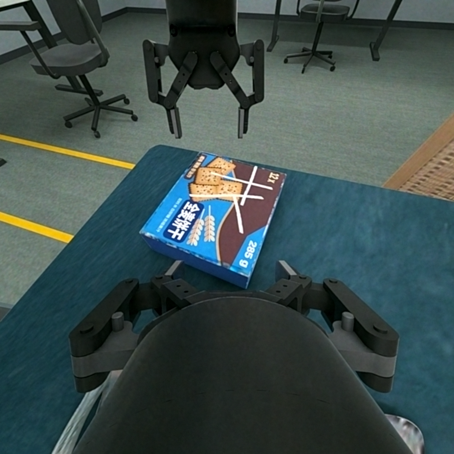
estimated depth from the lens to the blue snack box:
24.4 cm
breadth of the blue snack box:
14.2 cm
